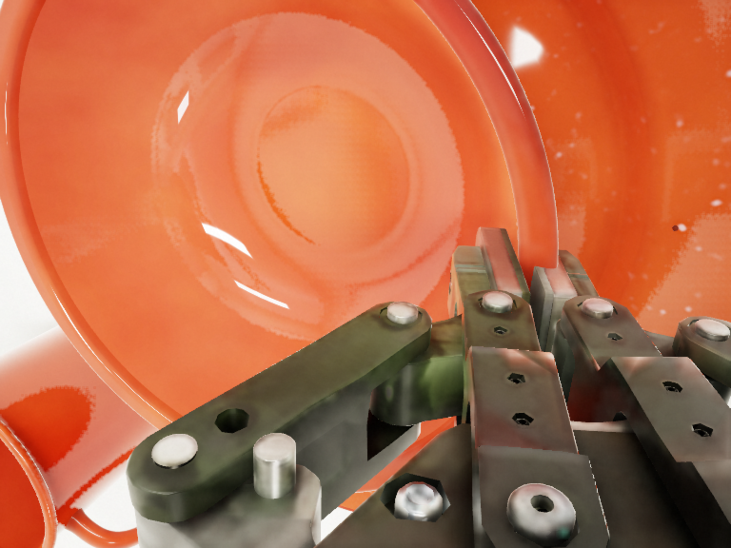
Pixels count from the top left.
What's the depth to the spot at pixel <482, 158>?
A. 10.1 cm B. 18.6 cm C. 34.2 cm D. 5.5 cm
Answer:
B.
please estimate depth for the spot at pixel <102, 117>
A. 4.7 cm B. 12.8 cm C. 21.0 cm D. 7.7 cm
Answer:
C.
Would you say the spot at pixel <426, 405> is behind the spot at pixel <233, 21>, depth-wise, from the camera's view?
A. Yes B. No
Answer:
B.
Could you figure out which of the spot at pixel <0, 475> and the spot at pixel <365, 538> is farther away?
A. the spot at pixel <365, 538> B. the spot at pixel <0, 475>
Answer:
B.
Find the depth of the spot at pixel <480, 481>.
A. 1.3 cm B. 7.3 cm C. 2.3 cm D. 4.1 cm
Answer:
B.
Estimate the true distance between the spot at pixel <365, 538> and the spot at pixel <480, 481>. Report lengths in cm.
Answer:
1.5 cm.
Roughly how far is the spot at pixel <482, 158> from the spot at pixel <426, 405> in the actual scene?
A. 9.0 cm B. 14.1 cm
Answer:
A.
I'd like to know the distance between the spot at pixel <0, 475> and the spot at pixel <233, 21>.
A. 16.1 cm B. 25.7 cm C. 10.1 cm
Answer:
B.
